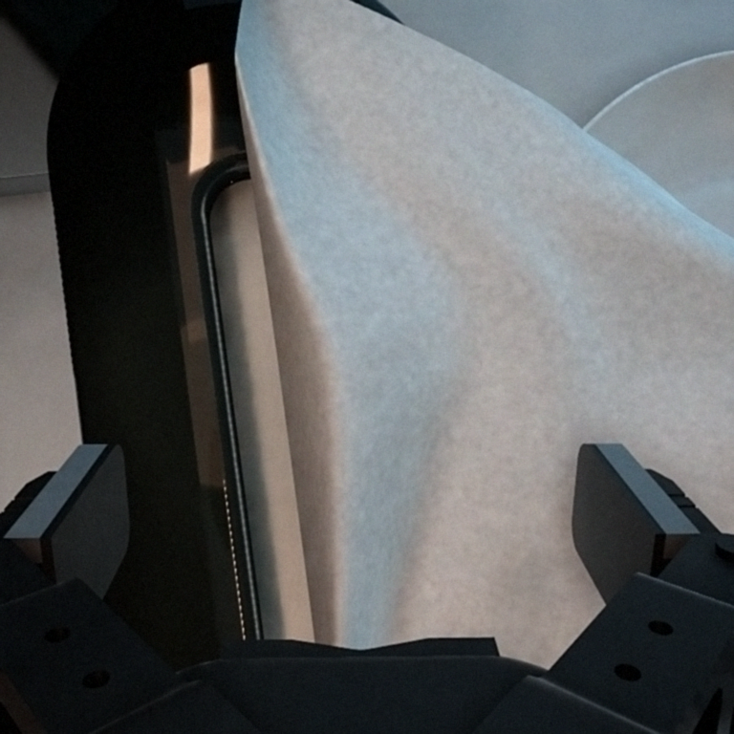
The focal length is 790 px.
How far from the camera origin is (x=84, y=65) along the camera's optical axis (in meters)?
0.216

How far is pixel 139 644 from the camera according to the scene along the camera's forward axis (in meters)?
0.078

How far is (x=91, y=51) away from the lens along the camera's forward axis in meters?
0.217

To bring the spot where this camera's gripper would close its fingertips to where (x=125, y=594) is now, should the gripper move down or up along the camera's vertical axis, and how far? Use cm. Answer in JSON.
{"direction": "down", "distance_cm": 3.8}

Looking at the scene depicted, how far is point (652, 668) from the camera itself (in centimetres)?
7.6

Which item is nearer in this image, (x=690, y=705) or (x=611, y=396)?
(x=690, y=705)

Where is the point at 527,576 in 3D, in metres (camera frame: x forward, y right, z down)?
(0.172, 0.035, 0.046)

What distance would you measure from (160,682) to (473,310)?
0.118m

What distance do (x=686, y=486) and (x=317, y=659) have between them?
0.115 m

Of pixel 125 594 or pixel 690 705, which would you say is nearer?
pixel 690 705

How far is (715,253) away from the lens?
0.587ft

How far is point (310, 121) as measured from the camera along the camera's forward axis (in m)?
0.172

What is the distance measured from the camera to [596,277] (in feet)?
0.584

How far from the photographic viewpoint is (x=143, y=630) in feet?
0.676

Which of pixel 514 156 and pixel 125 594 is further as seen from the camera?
pixel 125 594

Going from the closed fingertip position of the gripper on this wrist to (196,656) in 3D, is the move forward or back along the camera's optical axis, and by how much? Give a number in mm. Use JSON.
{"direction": "forward", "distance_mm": 46}

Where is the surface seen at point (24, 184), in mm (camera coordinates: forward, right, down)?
(378, -164, -87)

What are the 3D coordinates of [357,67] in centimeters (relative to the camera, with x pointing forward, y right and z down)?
(17.8, -0.2, -6.7)

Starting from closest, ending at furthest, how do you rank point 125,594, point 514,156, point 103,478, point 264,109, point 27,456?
point 103,478 < point 264,109 < point 514,156 < point 125,594 < point 27,456

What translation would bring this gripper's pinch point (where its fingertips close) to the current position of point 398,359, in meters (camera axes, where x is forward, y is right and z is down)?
(0.006, 0.009, -0.023)

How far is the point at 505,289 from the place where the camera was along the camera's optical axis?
0.175 metres

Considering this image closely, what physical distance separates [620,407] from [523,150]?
0.062m

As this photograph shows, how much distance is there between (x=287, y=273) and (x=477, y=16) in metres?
0.313

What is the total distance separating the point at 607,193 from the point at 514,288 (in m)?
0.032

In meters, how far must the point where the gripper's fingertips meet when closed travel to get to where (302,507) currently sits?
0.024

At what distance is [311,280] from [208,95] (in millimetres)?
85

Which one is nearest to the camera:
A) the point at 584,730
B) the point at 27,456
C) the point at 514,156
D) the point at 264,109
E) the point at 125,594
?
the point at 584,730
